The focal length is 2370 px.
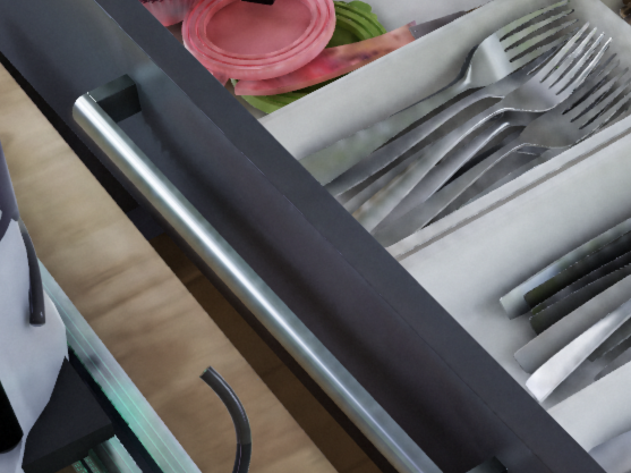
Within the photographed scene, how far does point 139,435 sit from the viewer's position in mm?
1099

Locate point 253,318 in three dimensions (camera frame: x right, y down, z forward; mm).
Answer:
(-34, 44, 1278)

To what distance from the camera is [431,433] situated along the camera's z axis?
1132 mm

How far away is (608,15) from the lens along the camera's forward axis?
133.1cm

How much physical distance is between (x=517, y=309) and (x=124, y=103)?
0.771 feet

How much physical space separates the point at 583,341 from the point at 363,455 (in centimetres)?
94.0

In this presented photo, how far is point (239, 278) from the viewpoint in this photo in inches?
45.70

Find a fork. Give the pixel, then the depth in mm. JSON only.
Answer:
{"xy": [334, 159], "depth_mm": 1307}

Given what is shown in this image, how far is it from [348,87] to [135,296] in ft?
0.61

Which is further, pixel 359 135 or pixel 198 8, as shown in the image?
pixel 198 8

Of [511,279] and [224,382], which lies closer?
[224,382]

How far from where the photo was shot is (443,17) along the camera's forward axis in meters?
1.38

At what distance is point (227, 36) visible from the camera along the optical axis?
1.38 meters

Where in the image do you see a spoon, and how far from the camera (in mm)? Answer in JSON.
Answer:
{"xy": [560, 365], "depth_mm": 1205}

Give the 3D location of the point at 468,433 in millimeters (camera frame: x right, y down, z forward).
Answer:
(70, 91, 1092)

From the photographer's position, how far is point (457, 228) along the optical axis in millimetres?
1252

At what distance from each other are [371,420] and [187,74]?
224 millimetres

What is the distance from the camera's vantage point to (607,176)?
49.60 inches

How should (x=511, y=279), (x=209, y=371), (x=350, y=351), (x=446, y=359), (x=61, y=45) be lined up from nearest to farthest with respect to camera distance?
(x=209, y=371), (x=446, y=359), (x=350, y=351), (x=511, y=279), (x=61, y=45)
